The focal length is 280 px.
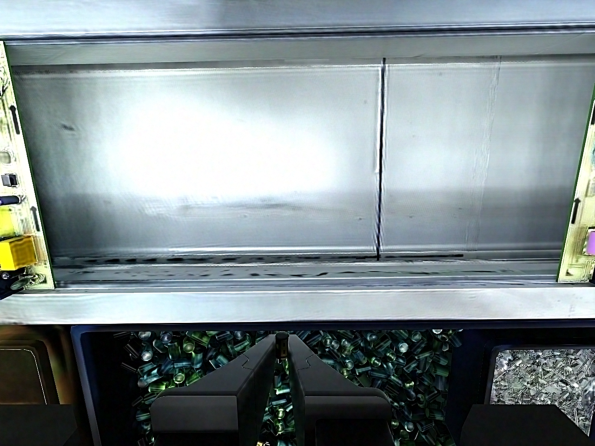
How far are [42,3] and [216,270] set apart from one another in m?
0.18

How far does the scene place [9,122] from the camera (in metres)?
0.16

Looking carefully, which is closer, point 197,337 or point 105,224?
point 197,337

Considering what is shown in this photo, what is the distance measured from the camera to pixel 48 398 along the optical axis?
194 mm

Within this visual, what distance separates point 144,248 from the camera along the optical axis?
24.0 centimetres

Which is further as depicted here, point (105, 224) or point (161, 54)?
point (105, 224)

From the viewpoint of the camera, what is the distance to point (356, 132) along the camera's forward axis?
0.717 ft

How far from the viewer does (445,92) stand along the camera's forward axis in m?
0.21

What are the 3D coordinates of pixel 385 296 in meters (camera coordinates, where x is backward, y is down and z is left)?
(-0.181, 0.047, -0.056)

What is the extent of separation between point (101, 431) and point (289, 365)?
7.03 inches

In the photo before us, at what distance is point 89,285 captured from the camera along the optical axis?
0.617 feet

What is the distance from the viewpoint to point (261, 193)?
0.23 meters

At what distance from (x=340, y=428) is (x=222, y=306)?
0.11 meters

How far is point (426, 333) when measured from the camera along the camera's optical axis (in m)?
0.24

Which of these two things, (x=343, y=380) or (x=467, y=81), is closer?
(x=343, y=380)

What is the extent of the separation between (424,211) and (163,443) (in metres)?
0.22

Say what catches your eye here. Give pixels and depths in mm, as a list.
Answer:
- metal rail (316, 297): 181 mm

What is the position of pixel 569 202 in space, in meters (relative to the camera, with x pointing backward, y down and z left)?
(-0.229, -0.016, -0.219)
